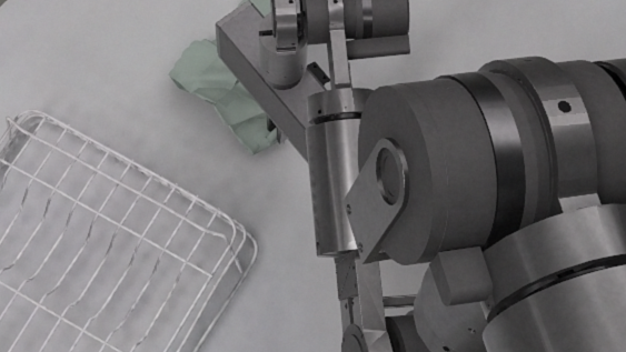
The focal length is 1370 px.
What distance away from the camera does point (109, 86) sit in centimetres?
155.1

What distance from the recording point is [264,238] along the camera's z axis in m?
1.501

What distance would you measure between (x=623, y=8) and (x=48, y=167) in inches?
26.95

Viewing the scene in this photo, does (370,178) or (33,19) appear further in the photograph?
(33,19)

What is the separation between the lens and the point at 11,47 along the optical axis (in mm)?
1562

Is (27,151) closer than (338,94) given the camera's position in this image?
No

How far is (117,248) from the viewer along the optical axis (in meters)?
1.492

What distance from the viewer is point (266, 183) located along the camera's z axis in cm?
152.1

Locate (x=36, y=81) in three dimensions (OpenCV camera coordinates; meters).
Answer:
(-0.316, -0.108, 1.550)

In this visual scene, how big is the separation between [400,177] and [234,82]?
0.721 metres

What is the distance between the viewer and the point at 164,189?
4.971 ft

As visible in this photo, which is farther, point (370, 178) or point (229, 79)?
point (229, 79)

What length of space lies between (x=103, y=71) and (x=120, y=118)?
6.1cm

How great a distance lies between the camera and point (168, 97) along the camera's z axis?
1.550 meters

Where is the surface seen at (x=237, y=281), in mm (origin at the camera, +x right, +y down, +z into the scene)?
(-82, 115, 1485)

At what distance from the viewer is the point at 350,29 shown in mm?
1214

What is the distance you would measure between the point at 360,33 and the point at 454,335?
30.6 centimetres

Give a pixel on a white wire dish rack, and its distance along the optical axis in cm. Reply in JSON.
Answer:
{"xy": [115, 154], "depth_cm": 147.7}
